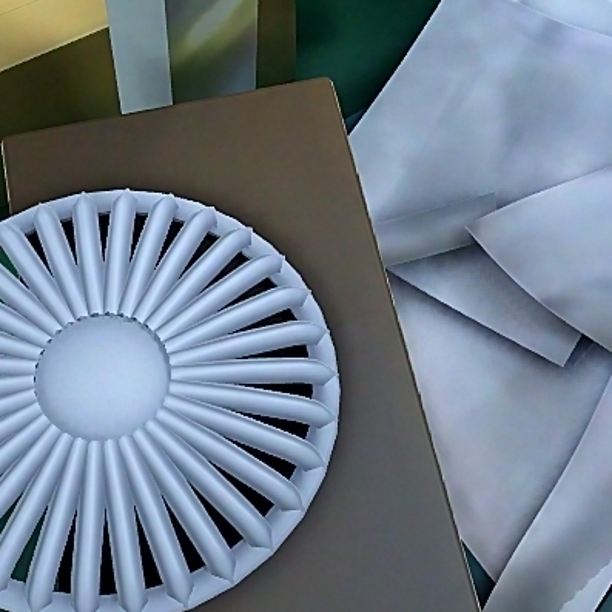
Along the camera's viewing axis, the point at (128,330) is 29.6 cm out.
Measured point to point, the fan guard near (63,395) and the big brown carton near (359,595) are 8.7 cm apart.
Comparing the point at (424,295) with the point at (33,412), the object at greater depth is the point at (424,295).
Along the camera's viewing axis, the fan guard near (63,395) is 28.9 cm out.
